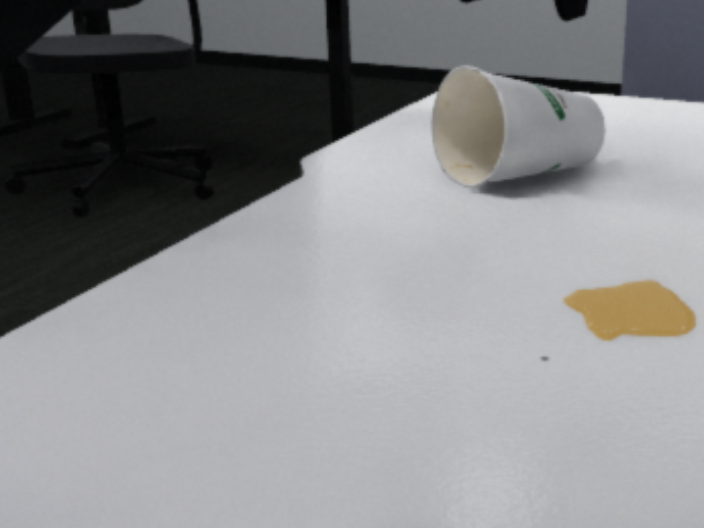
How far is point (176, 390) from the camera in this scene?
40.6 centimetres

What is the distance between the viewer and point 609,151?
0.769 metres

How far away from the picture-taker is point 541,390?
382 mm

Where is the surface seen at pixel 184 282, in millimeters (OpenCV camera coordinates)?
(-80, 10, 520)

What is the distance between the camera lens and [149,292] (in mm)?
508

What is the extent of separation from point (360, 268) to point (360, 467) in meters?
0.201

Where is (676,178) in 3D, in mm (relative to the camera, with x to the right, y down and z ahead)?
(257, -68, 686)

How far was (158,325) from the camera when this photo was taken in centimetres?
46.9

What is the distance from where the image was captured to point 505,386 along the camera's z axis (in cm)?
38.8

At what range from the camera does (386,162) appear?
747mm

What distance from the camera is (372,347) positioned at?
43.2cm
